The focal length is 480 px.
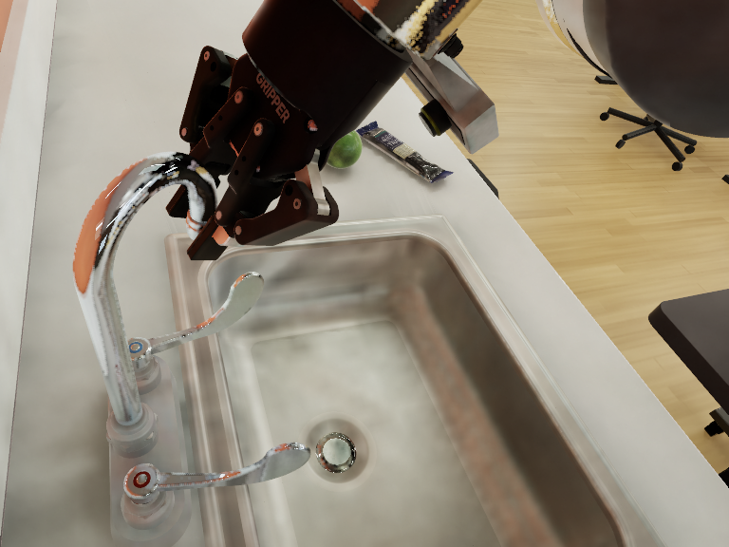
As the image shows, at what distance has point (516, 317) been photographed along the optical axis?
1.856 ft

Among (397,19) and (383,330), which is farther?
(383,330)

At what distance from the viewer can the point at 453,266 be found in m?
0.605

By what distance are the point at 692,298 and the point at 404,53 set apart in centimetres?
56.5

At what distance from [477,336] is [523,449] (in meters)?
0.132

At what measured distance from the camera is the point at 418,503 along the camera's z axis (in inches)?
19.89

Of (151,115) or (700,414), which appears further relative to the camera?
(700,414)

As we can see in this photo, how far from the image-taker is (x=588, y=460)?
1.480ft

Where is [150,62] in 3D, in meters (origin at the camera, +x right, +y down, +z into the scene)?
(-0.351, -0.347, 0.787)

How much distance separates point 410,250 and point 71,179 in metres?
0.421

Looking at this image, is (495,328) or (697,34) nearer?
(697,34)

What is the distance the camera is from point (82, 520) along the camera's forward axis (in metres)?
0.335

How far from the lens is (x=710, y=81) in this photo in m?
0.139

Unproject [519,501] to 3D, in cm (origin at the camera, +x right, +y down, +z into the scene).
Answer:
(16.6, 24.4, 51.2)

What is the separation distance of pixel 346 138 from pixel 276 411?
0.366m

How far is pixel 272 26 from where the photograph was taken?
0.721 ft

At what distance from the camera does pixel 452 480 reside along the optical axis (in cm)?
53.0

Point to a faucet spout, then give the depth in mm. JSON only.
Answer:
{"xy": [147, 173], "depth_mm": 230}

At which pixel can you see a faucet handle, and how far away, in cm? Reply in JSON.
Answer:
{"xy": [251, 286], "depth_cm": 38.4}
